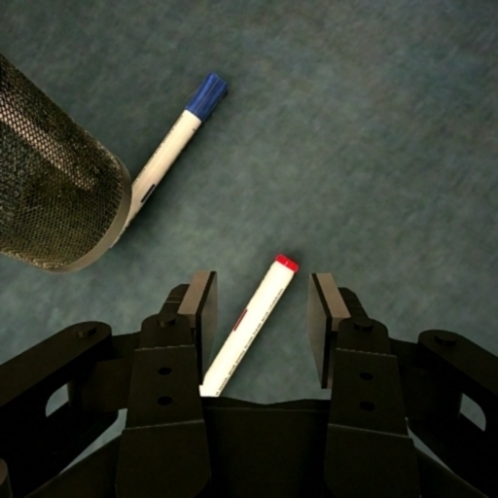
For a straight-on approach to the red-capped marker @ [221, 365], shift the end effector 25 millimeters left and 91 millimeters down.
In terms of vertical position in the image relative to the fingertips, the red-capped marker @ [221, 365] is further down.
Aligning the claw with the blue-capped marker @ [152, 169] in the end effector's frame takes 78 millimeters left and 21 millimeters up.
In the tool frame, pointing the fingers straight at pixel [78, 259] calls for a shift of 101 millimeters left and 16 millimeters down.
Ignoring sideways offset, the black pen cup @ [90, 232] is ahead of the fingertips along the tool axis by 90 millimeters.
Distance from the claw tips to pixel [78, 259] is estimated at 139 millimeters.
